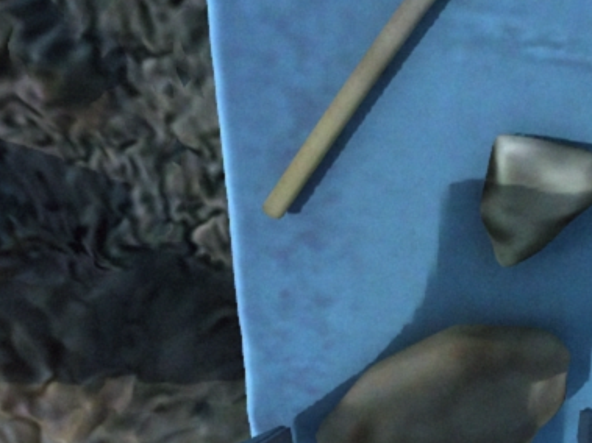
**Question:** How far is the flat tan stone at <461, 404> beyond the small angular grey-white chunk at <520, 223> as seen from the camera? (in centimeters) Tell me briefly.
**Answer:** Approximately 2.5 cm.

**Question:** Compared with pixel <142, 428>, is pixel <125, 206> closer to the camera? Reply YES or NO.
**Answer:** YES

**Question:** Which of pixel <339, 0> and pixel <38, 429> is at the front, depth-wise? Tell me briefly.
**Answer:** Pixel <339, 0>, I think.

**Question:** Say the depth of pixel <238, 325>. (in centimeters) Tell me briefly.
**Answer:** About 41.0 cm.

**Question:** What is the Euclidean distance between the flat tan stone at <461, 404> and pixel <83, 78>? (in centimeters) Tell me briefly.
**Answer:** Approximately 25.2 cm.

